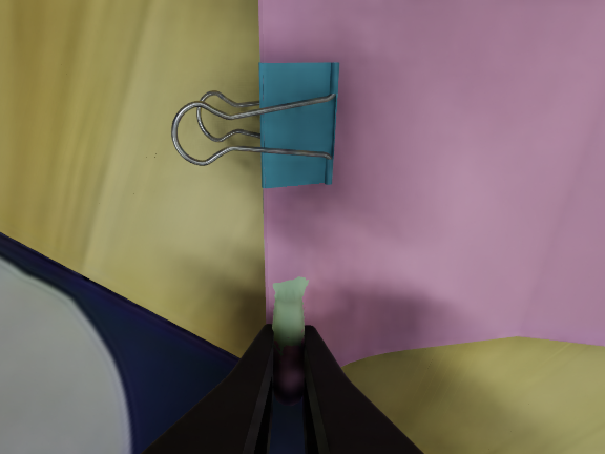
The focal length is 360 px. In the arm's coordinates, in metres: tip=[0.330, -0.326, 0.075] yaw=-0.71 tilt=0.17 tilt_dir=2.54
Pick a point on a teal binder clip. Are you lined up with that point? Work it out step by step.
Teal binder clip: at (289, 103)
Going straight down, the gripper lands at: (310, 256)
Error right in the picture ≈ -0.003 m
Error up in the picture ≈ 0.069 m
Picture right, in the arm's axes = (cos(yaw), sin(yaw)) = (cos(-0.71), sin(-0.71)) = (0.758, -0.652)
Picture up, in the arm's axes = (-sin(yaw), cos(yaw)) = (0.652, 0.758)
Move = error right × picture right + error up × picture up = -0.003 × (0.758, -0.652) + 0.069 × (0.652, 0.758) = (0.043, 0.054) m
Target = tip + move = (0.330, -0.326) + (0.043, 0.054) = (0.373, -0.272) m
Length of the move = √(0.043² + 0.054²) = 0.069 m
Lined up (within 0.02 m)? 0.069 ≥ 0.02, so no
